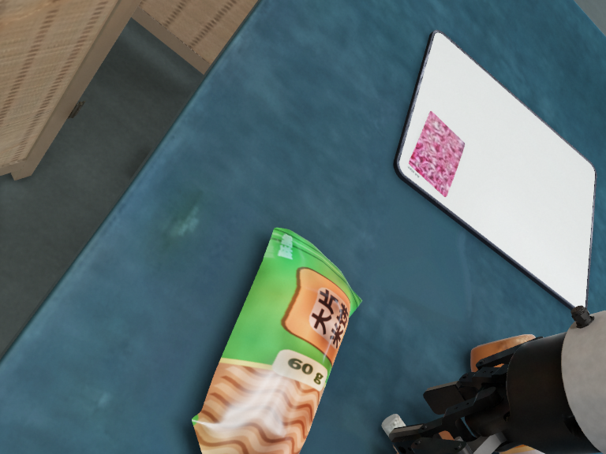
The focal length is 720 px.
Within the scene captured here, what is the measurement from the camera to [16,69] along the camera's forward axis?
0.884 m

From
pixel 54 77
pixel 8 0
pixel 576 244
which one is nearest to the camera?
pixel 8 0

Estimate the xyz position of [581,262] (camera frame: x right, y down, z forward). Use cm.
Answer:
(32.2, 4.2, 83.1)

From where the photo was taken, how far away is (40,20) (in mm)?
804

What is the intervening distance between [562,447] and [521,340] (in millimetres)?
205

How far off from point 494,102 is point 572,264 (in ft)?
0.677

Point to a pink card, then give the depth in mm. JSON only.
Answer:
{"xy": [438, 159], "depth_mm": 738}

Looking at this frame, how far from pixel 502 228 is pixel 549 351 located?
1.109ft

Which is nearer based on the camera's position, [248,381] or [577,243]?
[248,381]

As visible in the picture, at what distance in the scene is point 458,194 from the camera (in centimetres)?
74.1

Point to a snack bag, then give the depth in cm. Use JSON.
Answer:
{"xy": [252, 398], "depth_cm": 48.9}

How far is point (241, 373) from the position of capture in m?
0.496

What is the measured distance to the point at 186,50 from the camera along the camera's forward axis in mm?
1483

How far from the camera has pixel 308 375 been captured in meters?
0.509

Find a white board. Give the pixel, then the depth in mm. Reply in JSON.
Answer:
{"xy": [522, 165], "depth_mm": 827}

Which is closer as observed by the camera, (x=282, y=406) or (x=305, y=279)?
(x=282, y=406)

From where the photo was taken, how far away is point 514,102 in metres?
0.863

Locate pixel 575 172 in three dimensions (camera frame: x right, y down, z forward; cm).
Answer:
(33.8, -6.8, 89.1)

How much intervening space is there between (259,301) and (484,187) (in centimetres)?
34.6

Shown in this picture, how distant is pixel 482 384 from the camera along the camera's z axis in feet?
1.736
